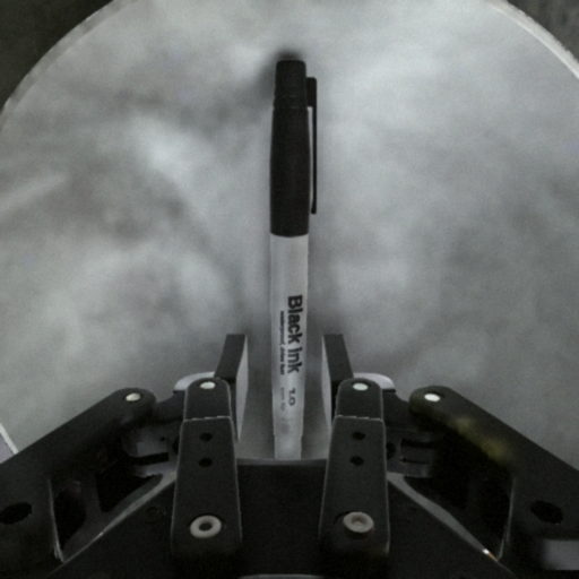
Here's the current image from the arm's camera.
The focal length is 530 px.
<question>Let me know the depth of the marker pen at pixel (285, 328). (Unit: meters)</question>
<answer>0.173 m</answer>
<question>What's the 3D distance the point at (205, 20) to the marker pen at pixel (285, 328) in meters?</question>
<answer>0.091 m</answer>
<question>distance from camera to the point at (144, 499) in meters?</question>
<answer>0.170 m</answer>
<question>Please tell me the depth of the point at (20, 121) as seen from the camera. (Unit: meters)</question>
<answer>0.119 m</answer>
